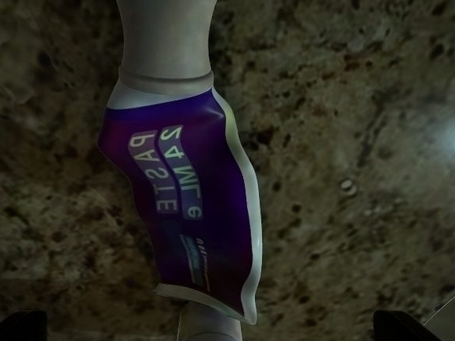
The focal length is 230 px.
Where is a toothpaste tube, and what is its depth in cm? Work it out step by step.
Location: (201, 180)
Opposite edges: (136, 213), (254, 170)
Apparent size = sqrt((254 - 136)^2 + (213 - 170)^2) = 126 px
Actual size ≈ 4.9 cm
Depth = focal length * actual size / apparent size = 230 * 4.9 / 126 = 8.9 cm
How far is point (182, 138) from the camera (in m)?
0.082
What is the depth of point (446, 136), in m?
0.103
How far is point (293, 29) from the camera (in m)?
0.087
